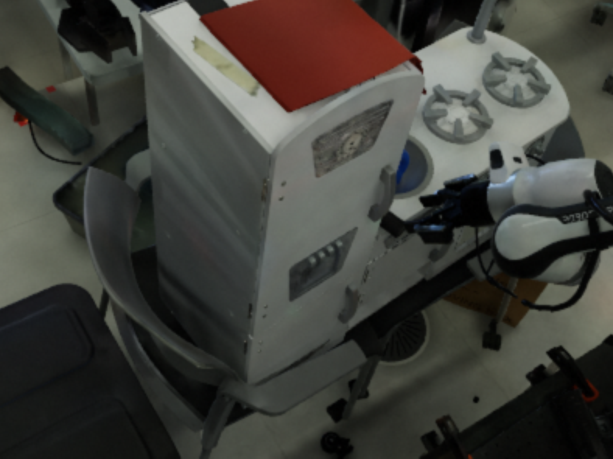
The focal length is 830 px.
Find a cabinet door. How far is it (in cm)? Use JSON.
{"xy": [301, 260], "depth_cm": 126.5}
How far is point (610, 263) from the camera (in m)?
2.564
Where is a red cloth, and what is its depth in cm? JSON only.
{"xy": [329, 33], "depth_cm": 112.4}
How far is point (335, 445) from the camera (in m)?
2.072
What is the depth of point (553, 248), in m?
1.062
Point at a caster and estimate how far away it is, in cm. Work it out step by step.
Location: (329, 444)
Edges: (322, 437), (351, 452)
Span in pixels = √((351 − 322)² + (452 − 437)²) = 33 px
Real span ≈ 8.1 cm
Distance = focal length × real span / span in pixels = 830 × 8.1 / 33 = 203.7 cm
